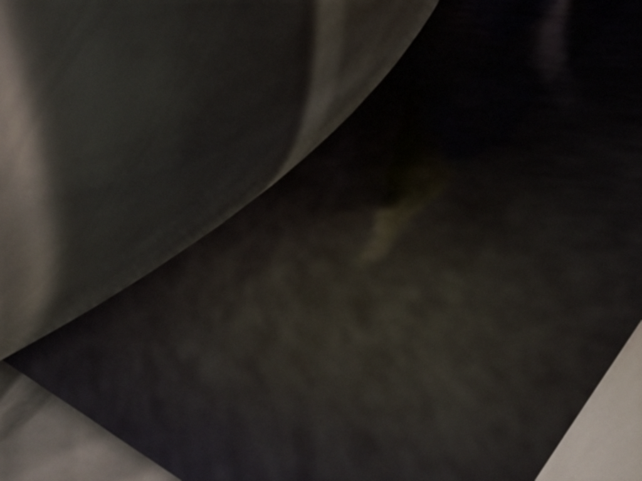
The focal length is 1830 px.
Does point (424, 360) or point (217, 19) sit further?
point (424, 360)

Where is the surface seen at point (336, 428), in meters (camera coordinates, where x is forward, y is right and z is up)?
(0.458, 0.004, -0.047)

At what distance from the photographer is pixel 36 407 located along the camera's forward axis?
471mm

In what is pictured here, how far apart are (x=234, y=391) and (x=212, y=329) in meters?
0.023

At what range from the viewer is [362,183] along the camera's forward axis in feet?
1.713

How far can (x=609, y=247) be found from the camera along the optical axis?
1.632ft

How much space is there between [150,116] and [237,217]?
5.22 inches

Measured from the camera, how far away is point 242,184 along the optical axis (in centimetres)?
44.9

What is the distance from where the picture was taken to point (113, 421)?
1.516 feet

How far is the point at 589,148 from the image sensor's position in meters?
0.527

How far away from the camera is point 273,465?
450 millimetres

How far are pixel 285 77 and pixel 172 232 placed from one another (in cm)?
5.2

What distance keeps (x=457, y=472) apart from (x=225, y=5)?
5.43 inches

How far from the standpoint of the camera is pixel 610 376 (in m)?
0.350

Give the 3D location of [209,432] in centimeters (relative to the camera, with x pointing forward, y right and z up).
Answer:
(45.9, -2.8, -4.8)

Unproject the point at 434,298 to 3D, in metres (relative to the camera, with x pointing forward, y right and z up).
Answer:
(0.488, 0.030, -0.015)

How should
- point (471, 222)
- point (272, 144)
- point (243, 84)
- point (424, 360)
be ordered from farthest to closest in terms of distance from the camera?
point (471, 222) → point (424, 360) → point (272, 144) → point (243, 84)

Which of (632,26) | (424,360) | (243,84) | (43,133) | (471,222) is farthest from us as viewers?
(632,26)

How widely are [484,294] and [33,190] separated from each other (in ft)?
0.493

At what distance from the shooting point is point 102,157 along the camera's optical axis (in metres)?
0.386

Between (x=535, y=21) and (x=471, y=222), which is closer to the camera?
(x=471, y=222)

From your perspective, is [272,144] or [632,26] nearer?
[272,144]

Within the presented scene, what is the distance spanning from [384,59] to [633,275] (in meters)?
0.090
